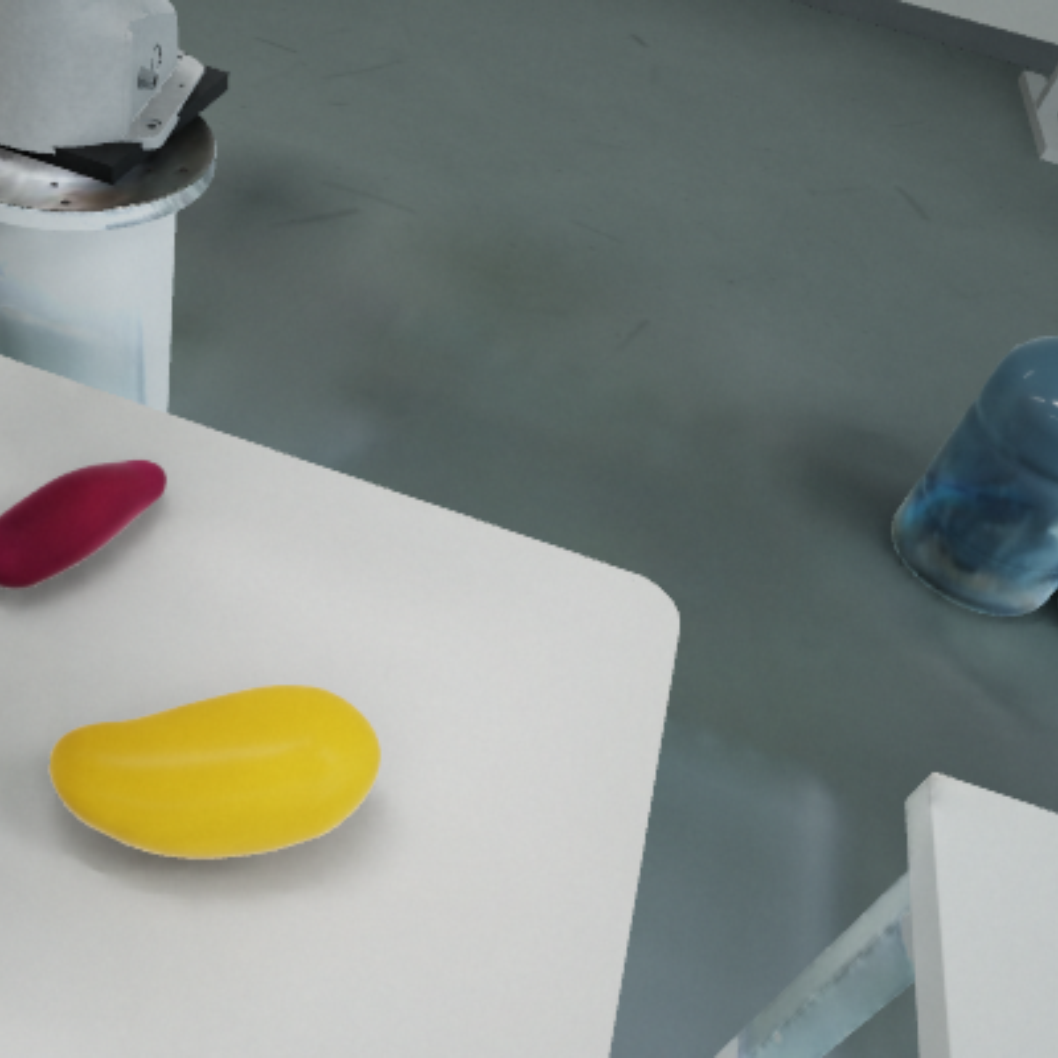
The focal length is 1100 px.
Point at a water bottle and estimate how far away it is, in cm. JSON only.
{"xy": [1011, 461], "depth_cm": 161.0}
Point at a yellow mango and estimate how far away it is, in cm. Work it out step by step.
Location: (136, 773)
Opposite edges: (73, 811), (377, 743)
Size in the image = √((377 − 73)² + (811 − 743)²) = 312 px
Actual size ≈ 12.3 cm
Depth = focal length × actual size ÷ size in the image = 1100 × 12.3 ÷ 312 = 43.4 cm
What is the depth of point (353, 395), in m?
1.901
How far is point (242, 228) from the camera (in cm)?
222.2
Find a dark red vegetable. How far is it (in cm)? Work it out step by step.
Location: (56, 535)
Opposite edges: (46, 484), (92, 553)
Size in the image = √((92 − 46)² + (553 − 484)²) = 83 px
Actual size ≈ 4.1 cm
Depth = focal length × actual size ÷ size in the image = 1100 × 4.1 ÷ 83 = 54.3 cm
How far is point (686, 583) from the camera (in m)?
1.707
